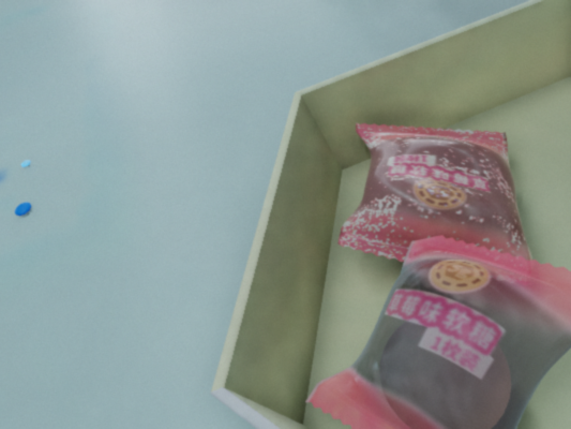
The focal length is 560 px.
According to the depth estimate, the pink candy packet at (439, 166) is 168 mm from the camera.
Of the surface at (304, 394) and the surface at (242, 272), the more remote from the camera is the surface at (242, 272).
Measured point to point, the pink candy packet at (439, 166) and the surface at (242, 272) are 75 mm apart.
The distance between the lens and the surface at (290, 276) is 161 mm.
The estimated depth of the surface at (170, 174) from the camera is 244 mm.
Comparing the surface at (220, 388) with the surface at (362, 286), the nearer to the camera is the surface at (220, 388).
